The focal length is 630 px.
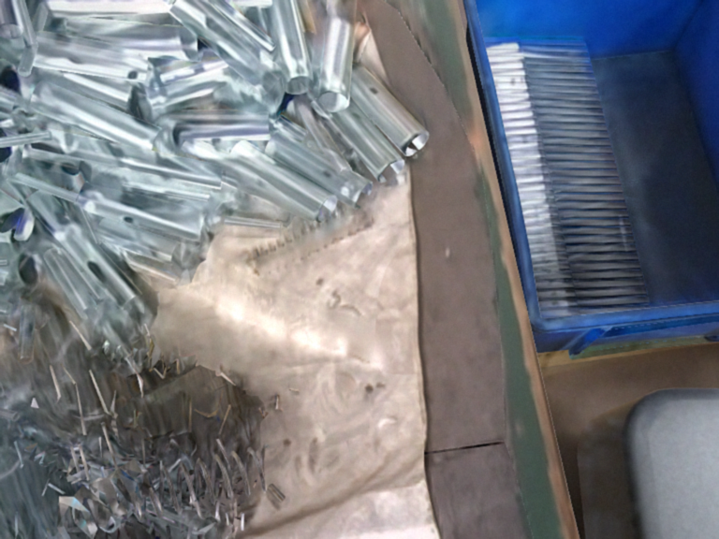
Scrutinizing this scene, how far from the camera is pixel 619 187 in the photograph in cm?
71.2

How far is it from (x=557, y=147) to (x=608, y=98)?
0.479 feet

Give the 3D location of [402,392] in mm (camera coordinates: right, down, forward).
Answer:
(25, 71, 364)

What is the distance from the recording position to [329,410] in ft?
1.198

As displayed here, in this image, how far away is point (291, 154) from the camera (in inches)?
15.86

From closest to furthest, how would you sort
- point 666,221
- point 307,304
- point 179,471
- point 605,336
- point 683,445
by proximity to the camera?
1. point 179,471
2. point 307,304
3. point 605,336
4. point 683,445
5. point 666,221

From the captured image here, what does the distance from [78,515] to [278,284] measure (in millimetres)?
168

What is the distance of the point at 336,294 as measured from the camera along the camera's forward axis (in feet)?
1.276

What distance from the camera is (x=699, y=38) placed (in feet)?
2.471

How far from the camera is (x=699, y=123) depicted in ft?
2.524

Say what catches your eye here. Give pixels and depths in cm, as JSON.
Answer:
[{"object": "grey tube", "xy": [388, 123], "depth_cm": 40.8}]

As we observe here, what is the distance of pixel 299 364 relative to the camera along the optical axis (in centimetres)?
37.6

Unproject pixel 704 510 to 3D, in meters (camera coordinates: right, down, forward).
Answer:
(0.335, 0.234, 0.613)

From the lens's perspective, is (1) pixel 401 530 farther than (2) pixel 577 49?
No

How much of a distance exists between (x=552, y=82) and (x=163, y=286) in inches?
21.15

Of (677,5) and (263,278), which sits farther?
(677,5)

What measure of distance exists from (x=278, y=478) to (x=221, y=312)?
107 millimetres

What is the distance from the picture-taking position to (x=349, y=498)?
34.1 centimetres
